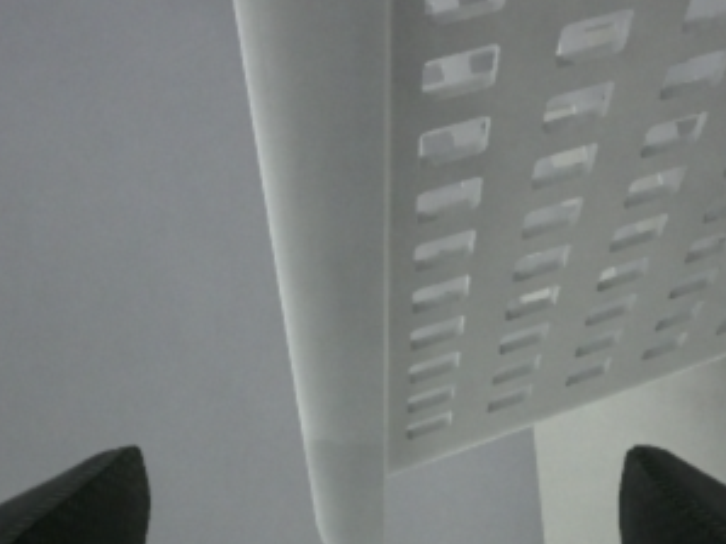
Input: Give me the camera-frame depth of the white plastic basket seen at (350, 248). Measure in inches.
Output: 3.8 inches
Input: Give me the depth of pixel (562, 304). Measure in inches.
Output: 5.9 inches
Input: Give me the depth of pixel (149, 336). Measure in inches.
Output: 23.4 inches
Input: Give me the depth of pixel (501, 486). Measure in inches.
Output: 23.5 inches
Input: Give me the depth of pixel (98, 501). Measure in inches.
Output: 4.5 inches
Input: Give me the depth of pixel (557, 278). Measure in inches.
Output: 5.6 inches
